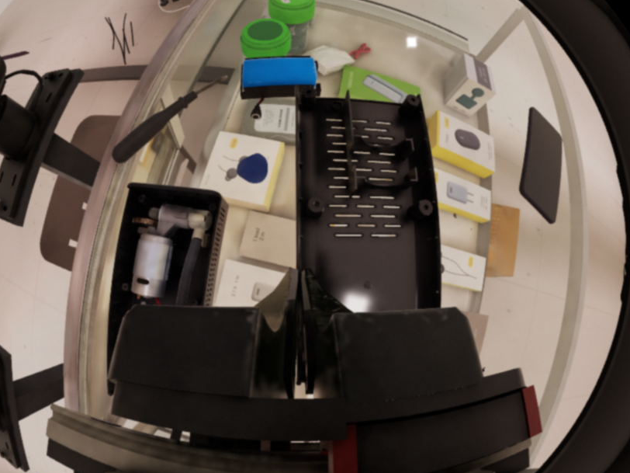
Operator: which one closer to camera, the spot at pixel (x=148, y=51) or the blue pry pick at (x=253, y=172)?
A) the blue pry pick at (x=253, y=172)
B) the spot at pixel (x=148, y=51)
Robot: A
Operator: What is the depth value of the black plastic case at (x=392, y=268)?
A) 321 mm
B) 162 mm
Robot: B
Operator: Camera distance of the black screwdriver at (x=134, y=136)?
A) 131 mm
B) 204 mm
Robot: B
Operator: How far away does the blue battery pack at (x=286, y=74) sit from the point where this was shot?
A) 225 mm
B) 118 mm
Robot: A
